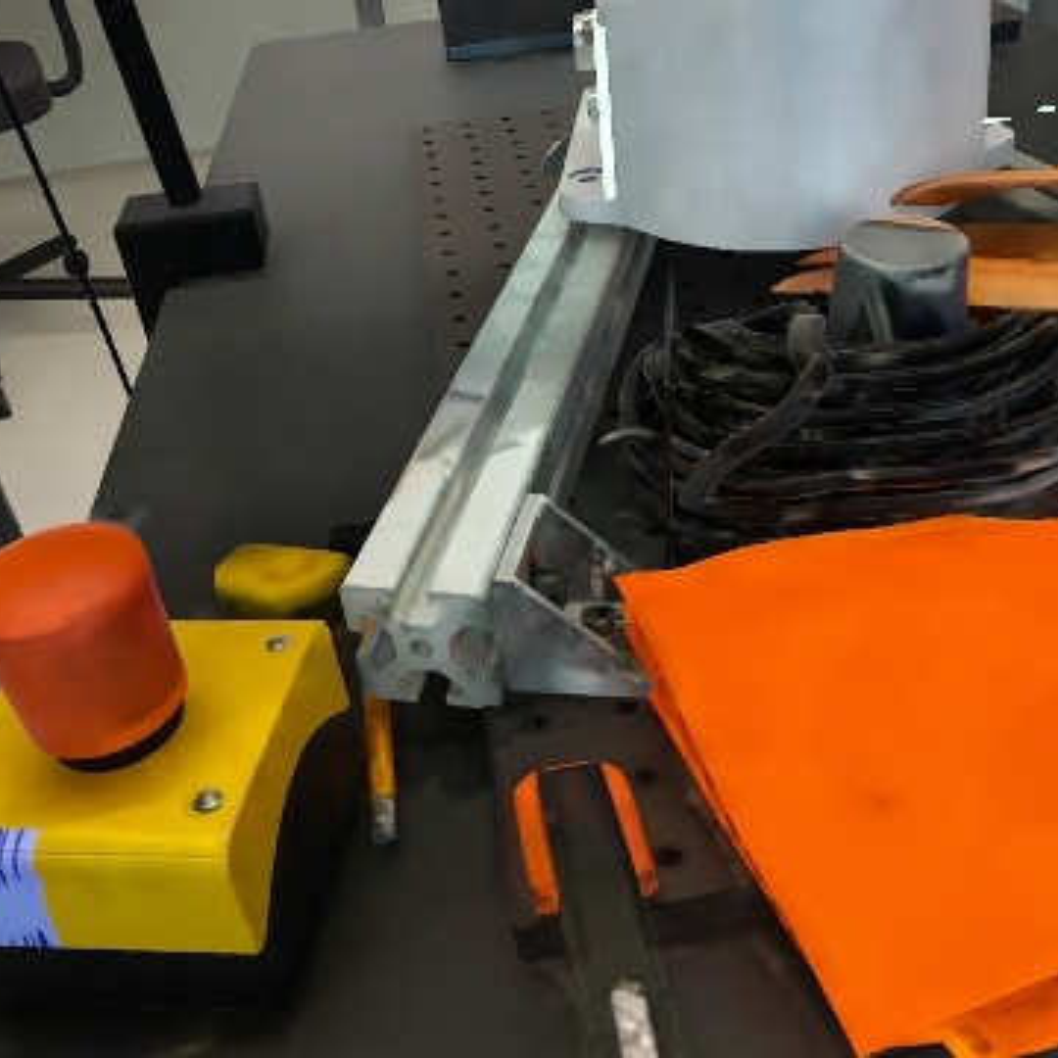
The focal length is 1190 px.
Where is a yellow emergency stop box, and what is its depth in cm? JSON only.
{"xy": [171, 759], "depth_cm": 25.7}
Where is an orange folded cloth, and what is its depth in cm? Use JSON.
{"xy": [985, 880], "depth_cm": 25.7}
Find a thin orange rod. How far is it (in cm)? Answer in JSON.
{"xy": [380, 765], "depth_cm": 31.8}
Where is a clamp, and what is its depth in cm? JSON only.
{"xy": [580, 818], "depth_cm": 26.0}
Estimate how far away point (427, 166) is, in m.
0.691
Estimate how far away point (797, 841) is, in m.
0.263
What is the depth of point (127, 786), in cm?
25.2
